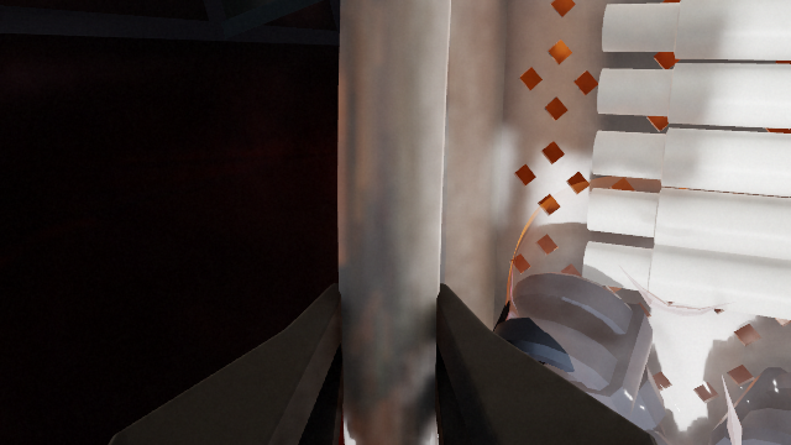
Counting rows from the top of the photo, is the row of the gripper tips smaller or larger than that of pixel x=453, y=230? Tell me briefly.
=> The row number is larger for the gripper tips.
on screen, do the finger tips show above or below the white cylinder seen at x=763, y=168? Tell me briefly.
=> In the photo, the finger tips are below the white cylinder seen at x=763, y=168.
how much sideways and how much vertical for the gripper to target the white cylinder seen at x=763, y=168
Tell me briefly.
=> 0.101 metres right and 0.019 metres up.
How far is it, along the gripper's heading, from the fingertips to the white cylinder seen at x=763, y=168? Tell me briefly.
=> Still 0.035 metres.
